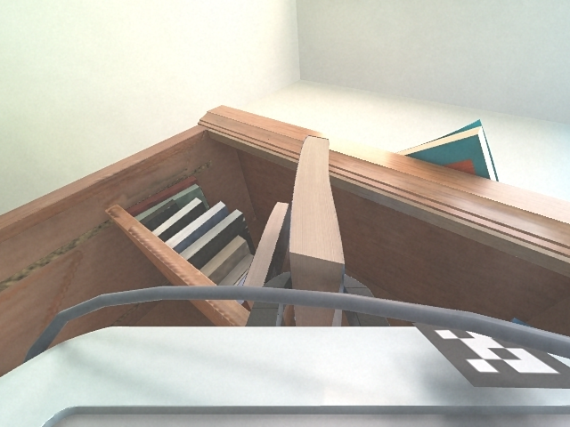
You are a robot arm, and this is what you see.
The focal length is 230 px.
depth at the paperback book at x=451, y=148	12.4 inches
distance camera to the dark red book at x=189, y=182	21.1 inches
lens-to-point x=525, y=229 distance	9.7 inches
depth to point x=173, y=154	19.7 inches
